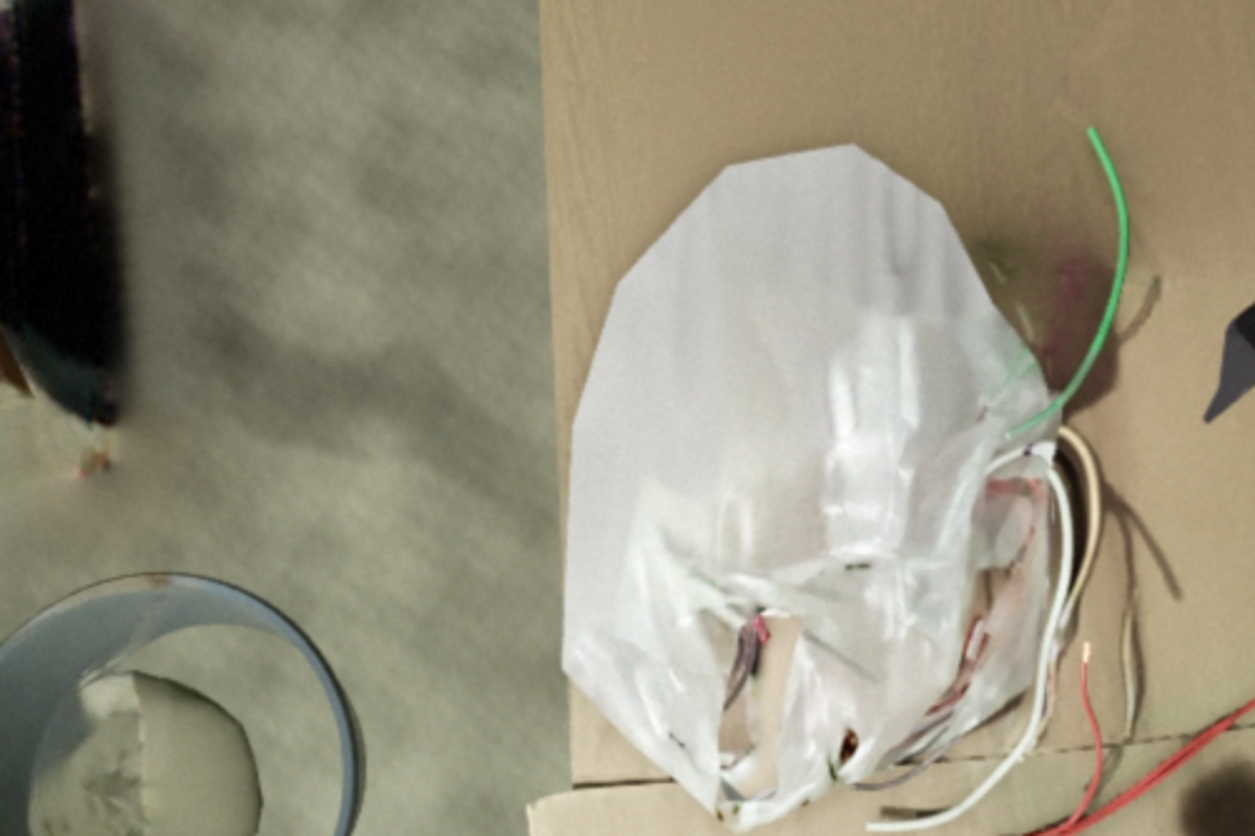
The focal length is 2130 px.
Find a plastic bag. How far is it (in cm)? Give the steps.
Pixel: (791, 327)
Endpoints: (737, 833), (891, 170)
Apparent size = sqrt((891 - 737)^2 + (833 - 170)^2) = 681 px
True size: about 30.9 cm
Depth = focal length * true size / apparent size = 2130 * 30.9 / 681 = 96.6 cm
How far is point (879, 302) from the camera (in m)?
0.953
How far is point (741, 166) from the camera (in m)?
1.003
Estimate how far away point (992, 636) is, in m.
0.976
